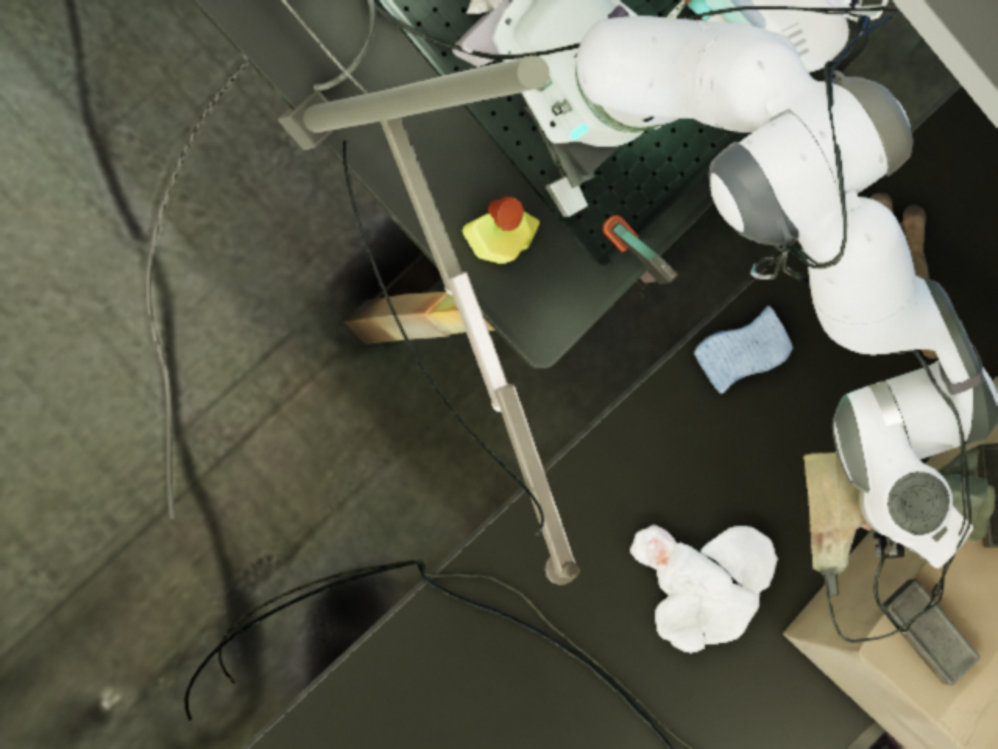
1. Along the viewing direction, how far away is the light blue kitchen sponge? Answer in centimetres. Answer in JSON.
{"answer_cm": 487}
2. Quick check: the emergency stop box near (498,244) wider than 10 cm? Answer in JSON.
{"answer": false}
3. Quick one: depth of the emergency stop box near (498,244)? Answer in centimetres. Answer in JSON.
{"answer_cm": 462}
